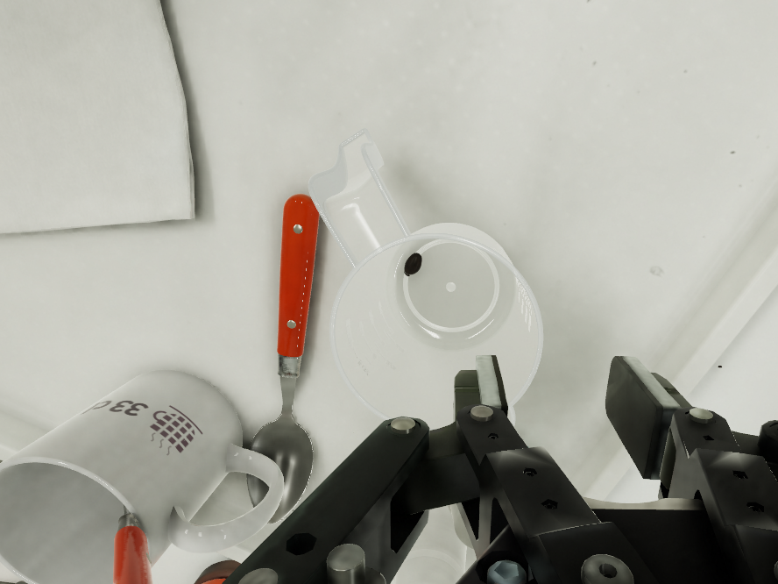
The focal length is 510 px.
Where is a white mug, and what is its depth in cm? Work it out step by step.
Position in the image: (69, 513)
Edges: (75, 415), (162, 553)
Apparent span = sqrt((162 - 75)^2 + (553 - 415)^2) = 163 px
True span: about 7.9 cm
Distance = focal length * true span / apparent span = 510 * 7.9 / 163 = 24.7 cm
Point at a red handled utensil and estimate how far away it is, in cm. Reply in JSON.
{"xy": [282, 436], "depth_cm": 31.2}
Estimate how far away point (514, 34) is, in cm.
23.1
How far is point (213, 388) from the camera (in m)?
0.303
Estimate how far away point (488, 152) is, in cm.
24.9
